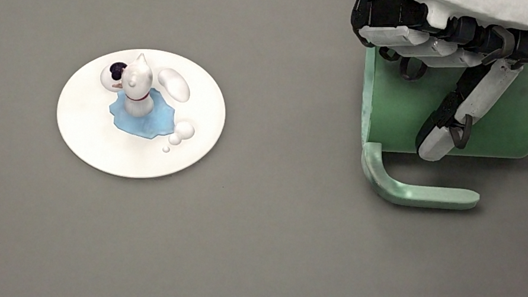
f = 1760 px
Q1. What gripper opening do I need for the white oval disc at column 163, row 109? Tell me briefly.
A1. roughly 0.107 meters

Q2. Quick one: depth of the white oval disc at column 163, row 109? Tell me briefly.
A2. 1.117 meters from the camera.

